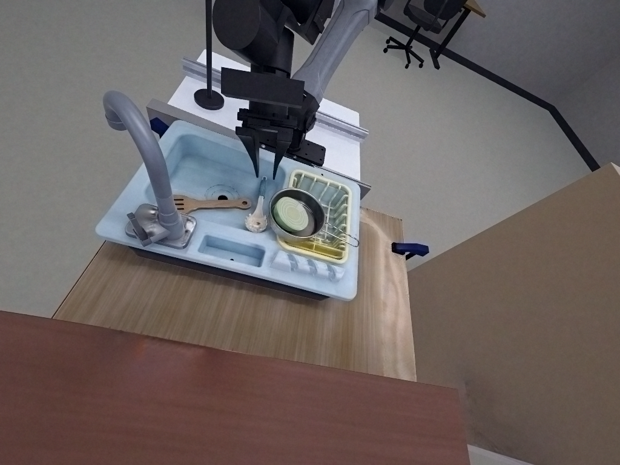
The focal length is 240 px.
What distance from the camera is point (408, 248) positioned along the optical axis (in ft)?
1.914

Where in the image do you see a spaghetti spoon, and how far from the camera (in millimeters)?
(257,217), 444 millimeters

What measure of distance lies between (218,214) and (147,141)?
24.7cm

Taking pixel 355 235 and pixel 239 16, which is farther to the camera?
pixel 355 235

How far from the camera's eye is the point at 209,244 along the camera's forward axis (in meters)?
0.401

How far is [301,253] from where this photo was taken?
410 millimetres

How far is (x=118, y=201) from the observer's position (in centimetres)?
35.5

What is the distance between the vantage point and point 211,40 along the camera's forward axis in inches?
21.44

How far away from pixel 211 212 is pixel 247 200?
0.074 metres

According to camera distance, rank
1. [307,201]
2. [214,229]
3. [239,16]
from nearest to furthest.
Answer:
[239,16] → [214,229] → [307,201]

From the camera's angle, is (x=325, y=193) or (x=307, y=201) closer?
(x=307, y=201)

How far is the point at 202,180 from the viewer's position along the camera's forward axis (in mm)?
485

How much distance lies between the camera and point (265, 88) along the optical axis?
27.1 centimetres

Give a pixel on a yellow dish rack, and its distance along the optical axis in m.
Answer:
(310,251), 0.418 m

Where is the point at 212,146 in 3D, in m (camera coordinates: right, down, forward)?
(-0.192, -0.169, 0.481)

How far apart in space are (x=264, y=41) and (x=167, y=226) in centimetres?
24.8

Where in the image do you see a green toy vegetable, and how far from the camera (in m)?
[288, 219], 0.386 m

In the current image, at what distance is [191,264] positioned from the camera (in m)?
0.386

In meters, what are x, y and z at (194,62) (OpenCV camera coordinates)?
(-0.310, -0.457, 0.657)

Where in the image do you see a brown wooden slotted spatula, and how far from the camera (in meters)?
(181,203), 0.439 meters

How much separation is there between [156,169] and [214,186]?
0.259 m
